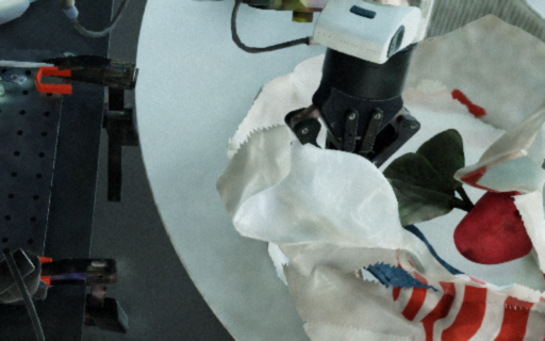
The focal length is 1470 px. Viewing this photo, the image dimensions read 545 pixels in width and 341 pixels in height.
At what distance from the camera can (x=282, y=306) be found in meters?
1.46

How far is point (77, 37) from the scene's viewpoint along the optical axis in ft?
5.27

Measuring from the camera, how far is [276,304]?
4.787ft

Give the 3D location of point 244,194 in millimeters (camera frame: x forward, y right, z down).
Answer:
(1253, -24, 20)

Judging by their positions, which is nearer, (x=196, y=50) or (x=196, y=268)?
(x=196, y=268)

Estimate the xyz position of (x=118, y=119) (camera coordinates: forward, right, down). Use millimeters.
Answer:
(1592, -167, -55)

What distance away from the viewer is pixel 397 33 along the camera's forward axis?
1202 mm

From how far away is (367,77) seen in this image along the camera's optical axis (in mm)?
1256

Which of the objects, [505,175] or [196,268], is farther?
[196,268]

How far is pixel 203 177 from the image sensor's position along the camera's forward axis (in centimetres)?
152.9

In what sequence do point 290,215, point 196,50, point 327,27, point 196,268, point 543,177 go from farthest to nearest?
point 196,50, point 196,268, point 543,177, point 290,215, point 327,27

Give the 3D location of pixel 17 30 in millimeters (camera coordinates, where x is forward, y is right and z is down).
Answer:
(1604, -278, -153)

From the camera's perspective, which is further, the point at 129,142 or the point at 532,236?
the point at 129,142

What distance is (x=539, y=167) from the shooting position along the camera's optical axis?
1.36m

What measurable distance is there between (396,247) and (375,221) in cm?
3.0

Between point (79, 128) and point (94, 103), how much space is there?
0.04m

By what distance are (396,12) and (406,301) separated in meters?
0.32

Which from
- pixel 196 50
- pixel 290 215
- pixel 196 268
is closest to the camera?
pixel 290 215

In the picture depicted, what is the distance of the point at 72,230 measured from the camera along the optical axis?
148.2 cm

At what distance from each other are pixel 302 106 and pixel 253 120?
93 millimetres

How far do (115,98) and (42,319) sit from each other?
27.0 cm

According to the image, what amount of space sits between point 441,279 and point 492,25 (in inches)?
13.07

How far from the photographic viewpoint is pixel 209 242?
1489 millimetres
